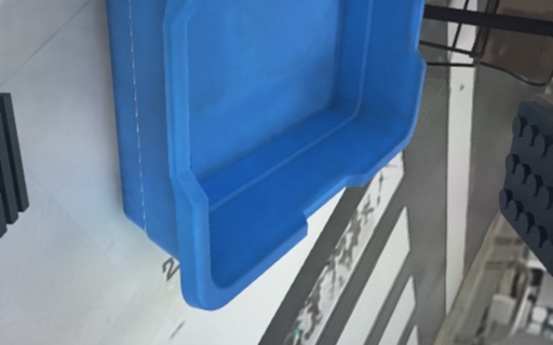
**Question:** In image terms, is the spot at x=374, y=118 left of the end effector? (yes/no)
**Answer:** no

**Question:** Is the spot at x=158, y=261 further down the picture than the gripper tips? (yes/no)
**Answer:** yes

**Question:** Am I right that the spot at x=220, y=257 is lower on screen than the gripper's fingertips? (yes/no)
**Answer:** yes

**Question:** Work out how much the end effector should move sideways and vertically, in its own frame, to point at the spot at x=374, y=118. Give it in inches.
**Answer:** 3.7 inches to the right / 5.0 inches down

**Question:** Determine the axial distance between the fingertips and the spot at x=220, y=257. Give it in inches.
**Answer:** ~7.3 inches

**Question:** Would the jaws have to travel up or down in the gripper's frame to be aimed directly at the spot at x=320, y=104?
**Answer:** down

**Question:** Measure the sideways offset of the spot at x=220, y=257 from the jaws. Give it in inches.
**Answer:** 1.1 inches to the left

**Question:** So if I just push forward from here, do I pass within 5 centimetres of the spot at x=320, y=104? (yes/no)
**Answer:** no

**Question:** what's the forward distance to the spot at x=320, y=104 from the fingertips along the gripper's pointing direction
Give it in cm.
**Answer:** ~40.6 centimetres

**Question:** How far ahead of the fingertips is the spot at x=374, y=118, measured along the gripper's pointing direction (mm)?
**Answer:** ~407 millimetres

